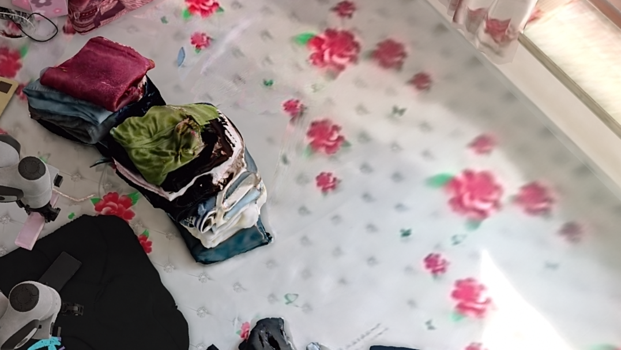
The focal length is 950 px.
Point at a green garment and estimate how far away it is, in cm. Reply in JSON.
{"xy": [145, 147], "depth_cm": 279.6}
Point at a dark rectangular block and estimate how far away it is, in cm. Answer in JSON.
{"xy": [55, 278], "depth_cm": 281.4}
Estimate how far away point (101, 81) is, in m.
2.848
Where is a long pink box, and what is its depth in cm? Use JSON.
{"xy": [38, 221], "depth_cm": 276.1}
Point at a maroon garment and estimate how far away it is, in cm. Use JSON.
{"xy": [113, 64], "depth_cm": 290.4}
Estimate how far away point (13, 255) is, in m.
2.867
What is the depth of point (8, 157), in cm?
251.9
